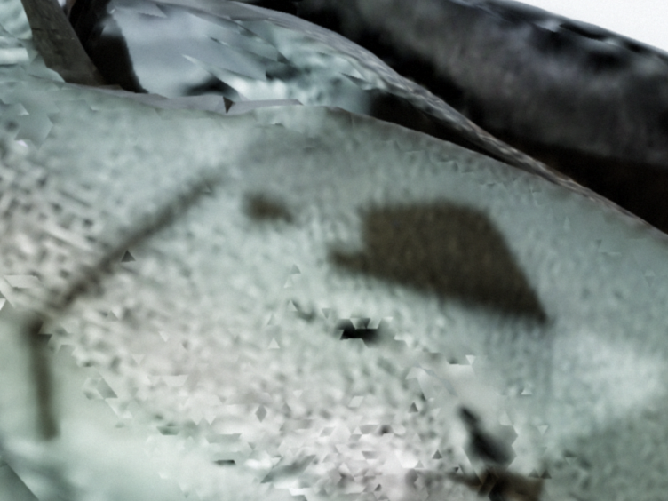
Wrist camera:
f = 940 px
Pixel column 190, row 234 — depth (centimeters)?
About 17.8 centimeters from the camera.
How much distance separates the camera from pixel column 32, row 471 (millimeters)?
Estimated at 191 millimeters.
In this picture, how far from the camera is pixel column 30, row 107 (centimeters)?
I'd say 17.5 centimeters.
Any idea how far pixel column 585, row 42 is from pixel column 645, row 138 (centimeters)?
roughly 3.2 centimeters
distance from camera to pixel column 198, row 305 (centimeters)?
About 18.1 centimeters from the camera.
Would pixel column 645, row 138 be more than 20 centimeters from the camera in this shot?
Yes
